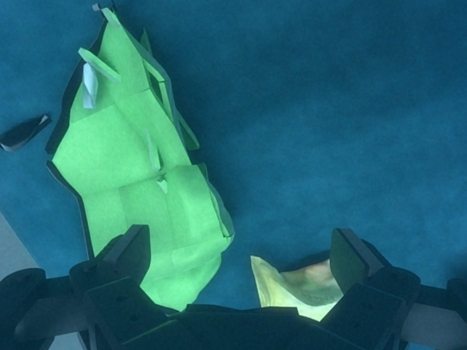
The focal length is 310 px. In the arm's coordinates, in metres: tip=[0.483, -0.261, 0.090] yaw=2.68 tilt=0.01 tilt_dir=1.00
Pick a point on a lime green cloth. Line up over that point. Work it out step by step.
Lime green cloth: pixel (99, 151)
Spot straight below the gripper: (238, 186)
Offset right in the image ~ -0.099 m
Offset up in the image ~ 0.030 m
Image right, in the arm's axes = (cos(yaw), sin(yaw)) = (cos(2.68), sin(2.68)) = (-0.895, 0.445)
Image up, in the arm's axes = (-sin(yaw), cos(yaw)) = (-0.445, -0.895)
Move = offset right * image right + offset up * image up = -0.099 * (-0.895, 0.445) + 0.030 * (-0.445, -0.895) = (0.075, -0.071) m
Target = tip + move = (0.483, -0.261) + (0.075, -0.071) = (0.558, -0.332) m
Length of the move = sqrt(0.075**2 + (-0.071)**2) = 0.103 m
Already lined up (within 0.02 m)? 0.103 >= 0.02, so no
